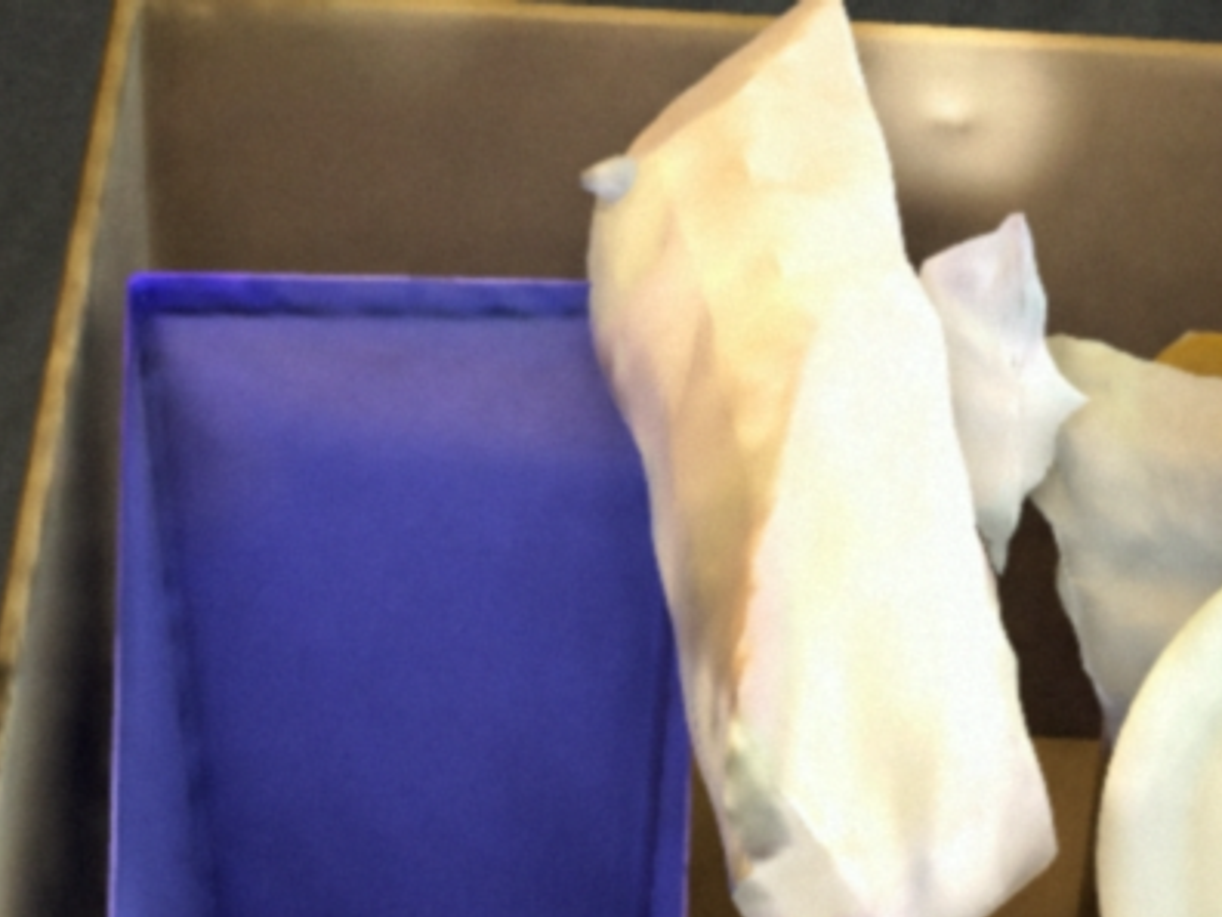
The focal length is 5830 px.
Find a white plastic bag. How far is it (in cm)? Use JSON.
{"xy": [794, 492], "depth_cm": 134.3}
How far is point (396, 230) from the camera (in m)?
1.590
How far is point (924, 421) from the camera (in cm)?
137.7
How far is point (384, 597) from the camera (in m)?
1.533
